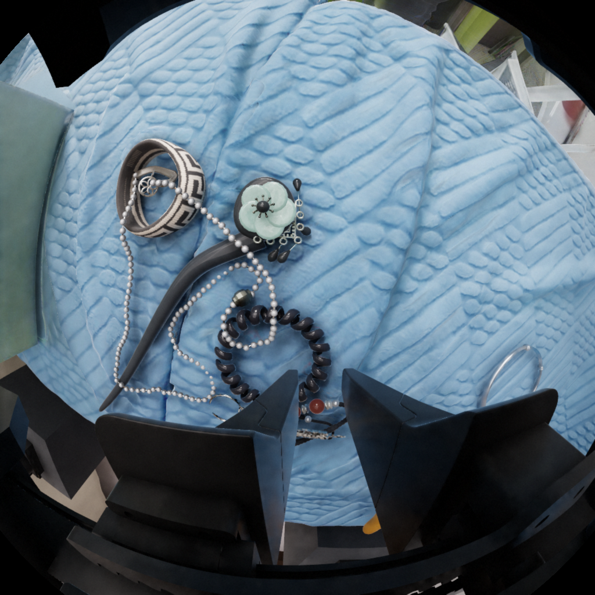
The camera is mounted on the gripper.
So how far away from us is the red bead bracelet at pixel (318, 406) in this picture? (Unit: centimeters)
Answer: 12.0 centimeters, roughly.
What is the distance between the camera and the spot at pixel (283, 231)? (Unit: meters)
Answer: It's roughly 0.105 meters from the lens.
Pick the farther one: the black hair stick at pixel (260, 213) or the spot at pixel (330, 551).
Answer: The spot at pixel (330, 551), it's more distant.
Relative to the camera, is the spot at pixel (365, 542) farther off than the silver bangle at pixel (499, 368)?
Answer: yep
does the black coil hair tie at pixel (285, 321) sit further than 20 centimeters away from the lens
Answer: nope
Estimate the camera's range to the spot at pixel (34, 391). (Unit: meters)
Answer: I'd say 0.206 meters.
